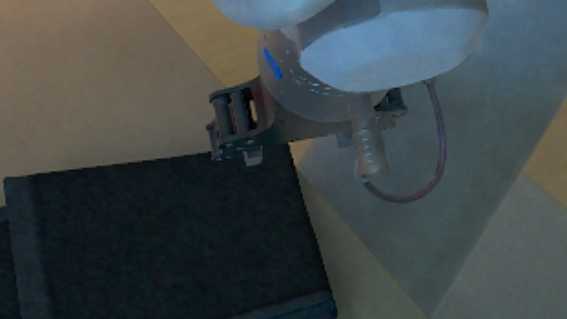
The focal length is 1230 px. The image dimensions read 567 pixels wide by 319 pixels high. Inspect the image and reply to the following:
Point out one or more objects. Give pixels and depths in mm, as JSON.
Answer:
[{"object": "folded black towel", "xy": [126, 252], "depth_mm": 623}]

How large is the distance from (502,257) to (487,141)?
31.2 cm

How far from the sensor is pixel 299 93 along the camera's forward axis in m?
0.457

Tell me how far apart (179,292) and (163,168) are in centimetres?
9.9

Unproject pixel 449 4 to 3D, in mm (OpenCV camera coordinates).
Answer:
(46, -43, 345)

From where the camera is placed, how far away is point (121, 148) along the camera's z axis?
28.50 inches

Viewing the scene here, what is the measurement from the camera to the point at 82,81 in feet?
2.571

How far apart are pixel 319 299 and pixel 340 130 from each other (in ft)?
0.270

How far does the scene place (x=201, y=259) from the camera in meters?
0.619

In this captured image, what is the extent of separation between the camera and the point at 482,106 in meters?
0.986

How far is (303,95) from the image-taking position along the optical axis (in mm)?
456

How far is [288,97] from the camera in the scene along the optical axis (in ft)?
1.540

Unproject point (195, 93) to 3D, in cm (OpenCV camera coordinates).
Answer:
(-5.4, -4.1, 76.2)

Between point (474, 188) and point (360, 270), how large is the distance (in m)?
0.408

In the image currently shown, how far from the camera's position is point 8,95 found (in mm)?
777
